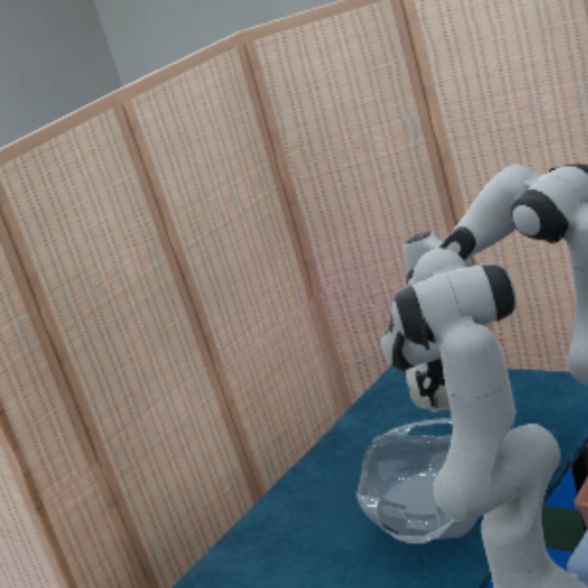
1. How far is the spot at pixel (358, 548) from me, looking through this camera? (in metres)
2.61 metres
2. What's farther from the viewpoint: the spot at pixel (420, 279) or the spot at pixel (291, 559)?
the spot at pixel (291, 559)
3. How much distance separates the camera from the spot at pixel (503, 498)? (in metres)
2.07 metres
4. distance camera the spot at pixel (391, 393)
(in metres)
3.24 metres
